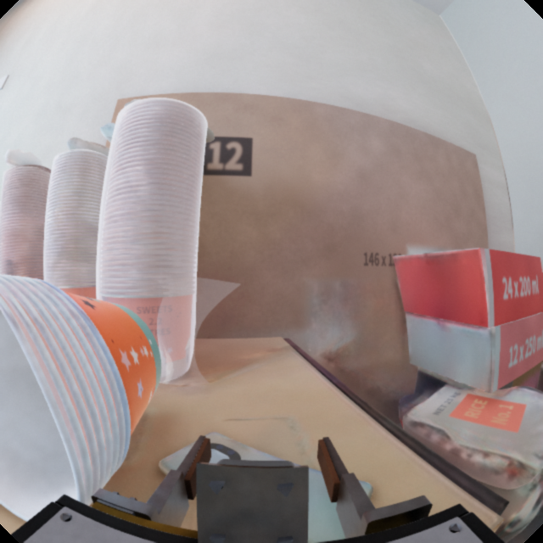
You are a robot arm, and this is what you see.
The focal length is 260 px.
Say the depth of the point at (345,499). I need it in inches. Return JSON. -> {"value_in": 3.0}
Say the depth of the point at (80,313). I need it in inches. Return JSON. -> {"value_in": 5.0}
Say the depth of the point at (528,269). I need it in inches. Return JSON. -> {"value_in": 17.9}
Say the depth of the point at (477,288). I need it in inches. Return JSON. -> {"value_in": 16.8}
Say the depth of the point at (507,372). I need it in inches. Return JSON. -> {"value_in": 15.2}
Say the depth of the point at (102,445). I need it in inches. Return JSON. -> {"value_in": 3.5}
